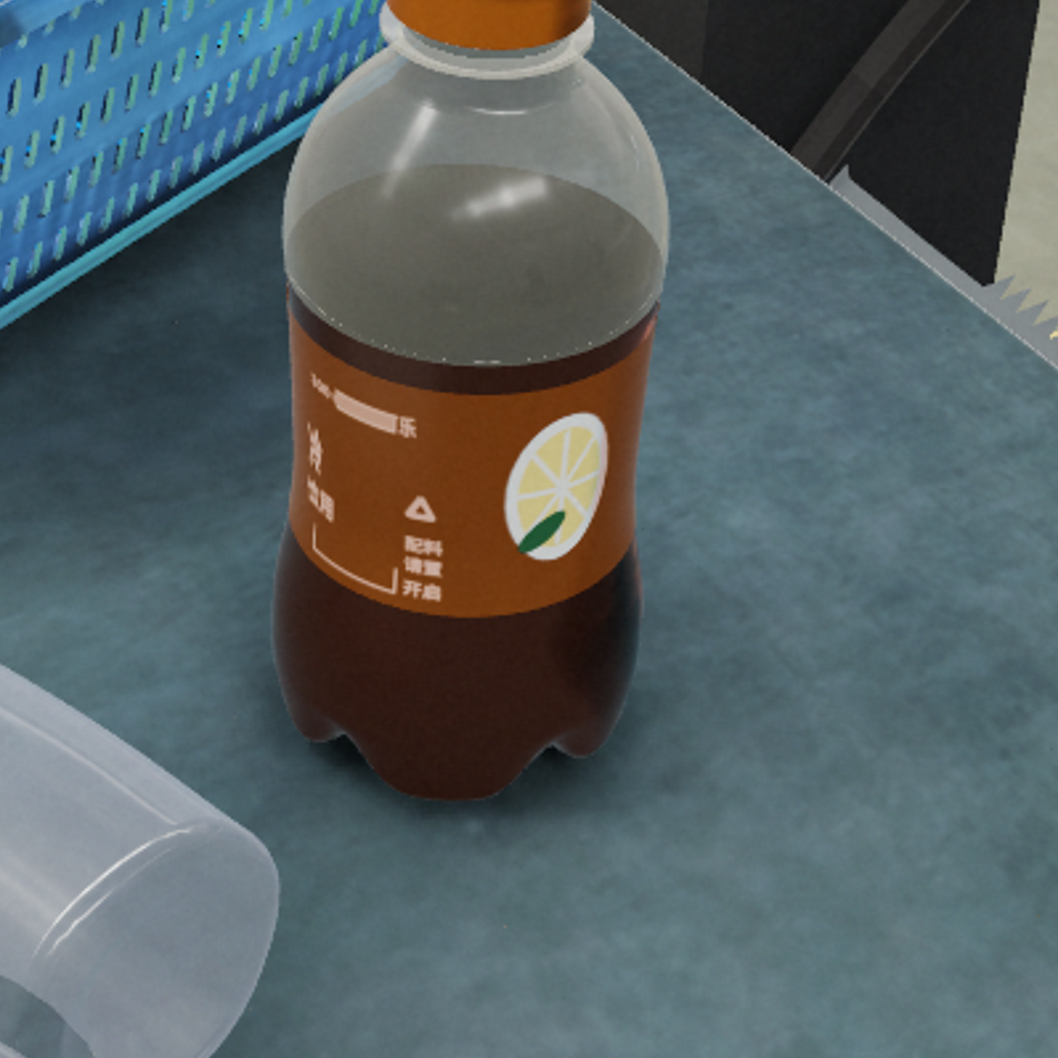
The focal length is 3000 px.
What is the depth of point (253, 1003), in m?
0.467
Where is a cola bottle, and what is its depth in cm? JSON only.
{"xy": [518, 544], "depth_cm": 47.9}
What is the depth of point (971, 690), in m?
0.546
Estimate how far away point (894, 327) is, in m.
0.645
